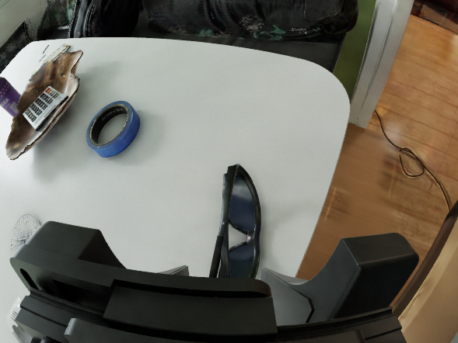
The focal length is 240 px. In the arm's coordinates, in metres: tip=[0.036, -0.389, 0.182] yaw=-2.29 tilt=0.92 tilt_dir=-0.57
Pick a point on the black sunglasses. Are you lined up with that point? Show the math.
Black sunglasses: at (234, 261)
Going straight down, the gripper lands at: (242, 274)
Error right in the image ≈ -0.010 m
Error up in the image ≈ 0.015 m
Image right, in the arm's axes = (cos(yaw), sin(yaw)) = (cos(-2.29), sin(-2.29)) = (-0.659, -0.752)
Image up, in the arm's axes = (-sin(yaw), cos(yaw)) = (0.752, -0.659)
Move = error right · image right + error up · image up = -0.010 · (-0.659, -0.752) + 0.015 · (0.752, -0.659) = (0.018, -0.002) m
New position = tip + move = (0.036, -0.389) + (0.018, -0.002) = (0.054, -0.391) m
Length of the move = √(0.018² + (-0.002)²) = 0.018 m
Lined up (within 0.02 m)? 0.018 < 0.02, so yes
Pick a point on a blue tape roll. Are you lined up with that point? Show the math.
Blue tape roll: at (102, 116)
Going straight down, the gripper lands at: (242, 274)
Error right in the image ≈ -0.241 m
Error up in the image ≈ 0.231 m
Image right, in the arm's axes = (cos(yaw), sin(yaw)) = (cos(-2.29), sin(-2.29)) = (-0.659, -0.752)
Image up, in the arm's axes = (-sin(yaw), cos(yaw)) = (0.752, -0.659)
Move = error right · image right + error up · image up = -0.241 · (-0.659, -0.752) + 0.231 · (0.752, -0.659) = (0.333, 0.029) m
New position = tip + move = (0.036, -0.389) + (0.333, 0.029) = (0.369, -0.360) m
Length of the move = √(0.333² + 0.029²) = 0.334 m
Lined up (within 0.02 m)? 0.334 ≥ 0.02, so no
